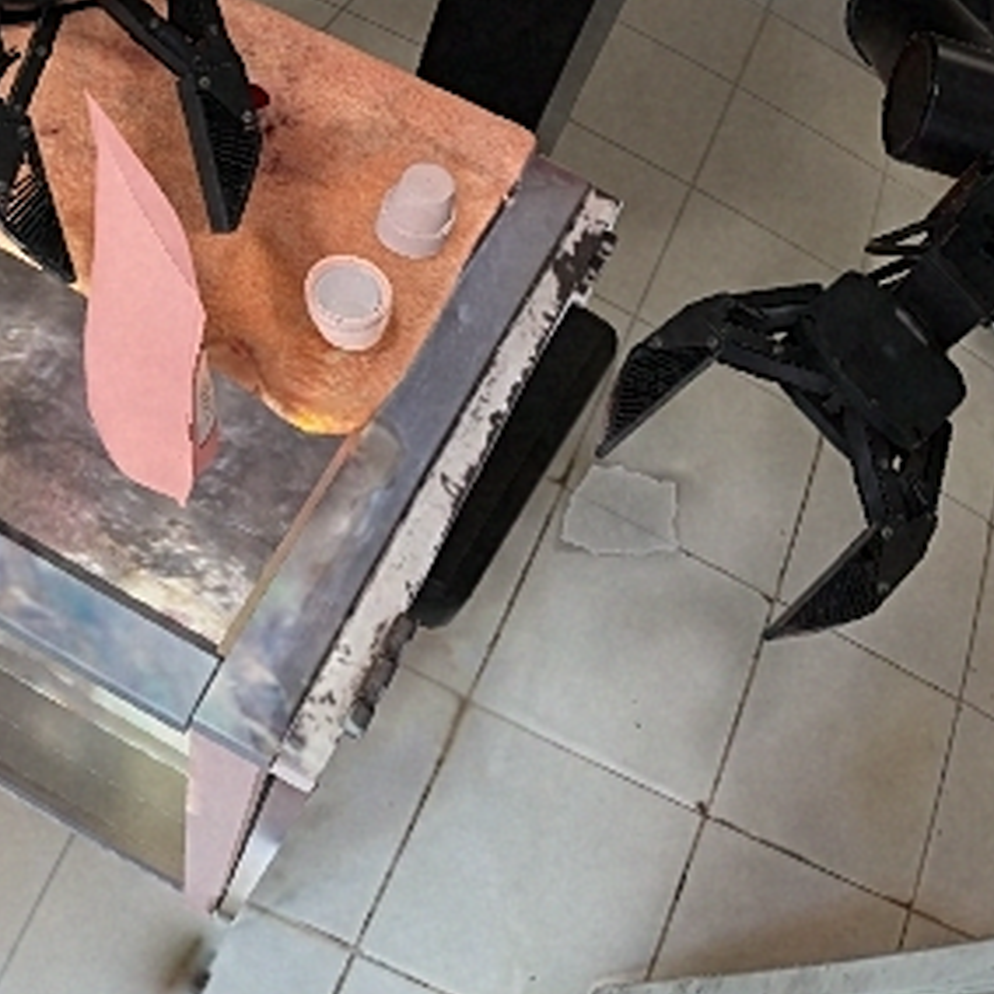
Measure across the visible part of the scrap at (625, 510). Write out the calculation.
Physical size ≈ 17.7 cm
Edge pixels: (571, 506), (675, 514)
Apparent size = √((675 - 571)² + (514 - 506)²) = 104 px
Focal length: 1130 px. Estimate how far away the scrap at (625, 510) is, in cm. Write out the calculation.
Depth = focal length × physical size / apparent size = 1130 × 17.7 / 104 = 192.3 cm
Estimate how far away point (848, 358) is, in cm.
47.7
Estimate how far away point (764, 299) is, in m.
0.50
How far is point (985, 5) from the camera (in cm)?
68.2
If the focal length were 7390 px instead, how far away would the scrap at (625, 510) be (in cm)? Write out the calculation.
Depth = focal length × physical size / apparent size = 7390 × 17.7 / 104 = 1257.7 cm
